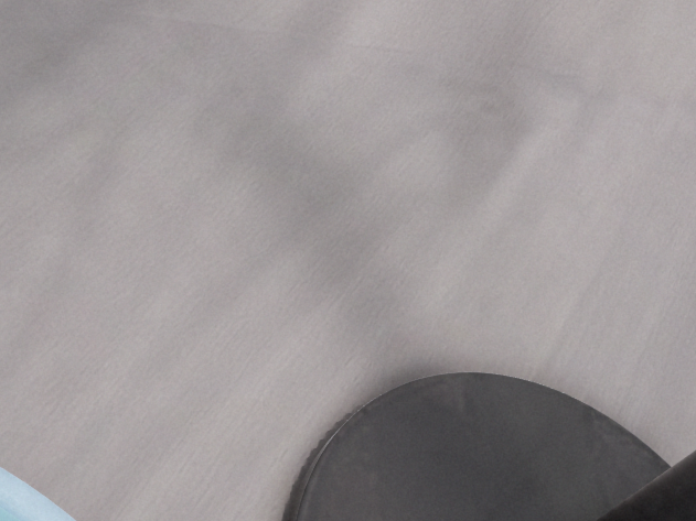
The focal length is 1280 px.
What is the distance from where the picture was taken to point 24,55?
298 millimetres

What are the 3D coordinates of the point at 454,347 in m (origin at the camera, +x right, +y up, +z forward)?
(0.026, -0.021, 0.307)

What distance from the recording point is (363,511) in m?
0.26

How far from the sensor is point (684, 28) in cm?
44.5

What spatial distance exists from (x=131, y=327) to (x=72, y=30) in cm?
8.6

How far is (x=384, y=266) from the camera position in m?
0.31

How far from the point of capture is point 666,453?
0.32 meters

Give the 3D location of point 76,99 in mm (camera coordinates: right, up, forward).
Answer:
(-64, 38, 298)

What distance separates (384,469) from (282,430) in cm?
2.3

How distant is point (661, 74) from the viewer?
42.1 cm

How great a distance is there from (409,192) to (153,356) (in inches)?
3.73

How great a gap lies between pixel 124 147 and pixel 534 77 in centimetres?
14.5

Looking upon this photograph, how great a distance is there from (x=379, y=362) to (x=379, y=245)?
3.5cm

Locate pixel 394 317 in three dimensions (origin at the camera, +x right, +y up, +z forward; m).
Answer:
(0.011, -0.014, 0.304)

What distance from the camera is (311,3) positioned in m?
0.36

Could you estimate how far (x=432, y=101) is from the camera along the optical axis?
0.36 meters

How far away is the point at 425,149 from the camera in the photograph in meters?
0.34
